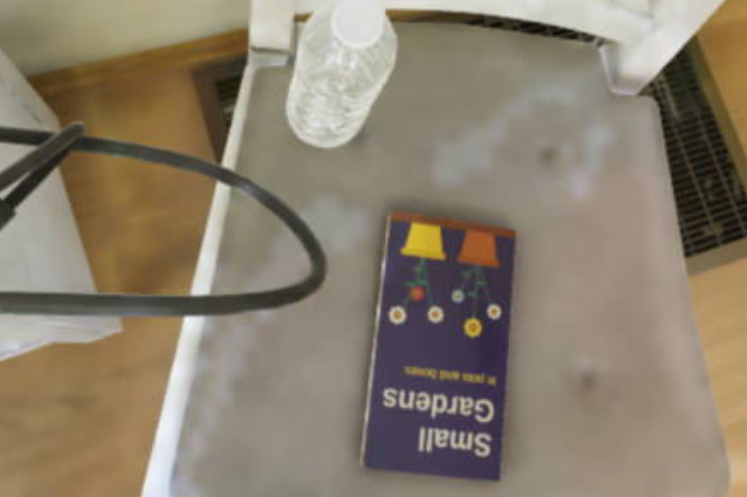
In reality, the purple paperback book is 105 mm wide.
The true length of the purple paperback book, not its pixel size, is 188 mm.
